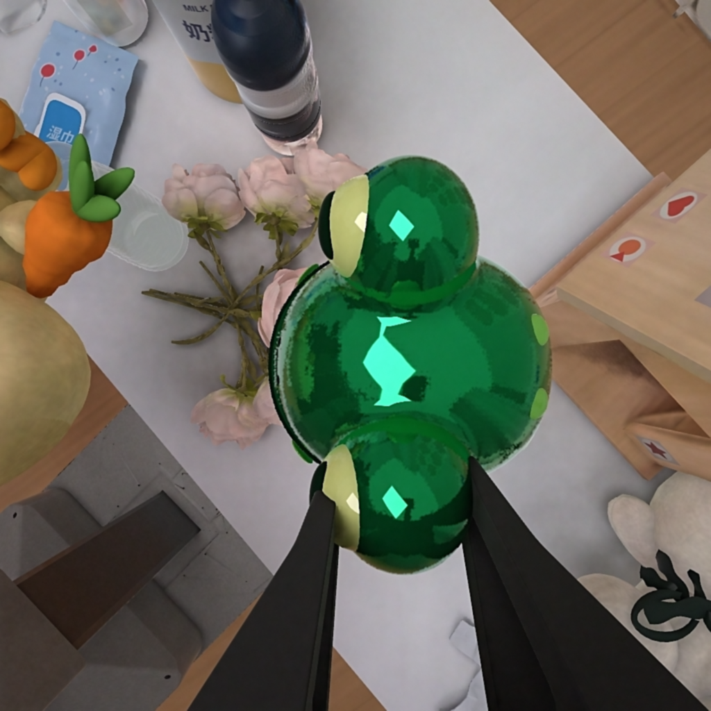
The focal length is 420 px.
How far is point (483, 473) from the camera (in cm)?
11.2
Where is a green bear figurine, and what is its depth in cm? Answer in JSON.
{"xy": [421, 367], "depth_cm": 11.4}
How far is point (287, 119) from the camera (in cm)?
39.8
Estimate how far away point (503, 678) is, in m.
0.10
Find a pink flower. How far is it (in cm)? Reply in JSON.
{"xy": [278, 294], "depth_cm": 39.4}
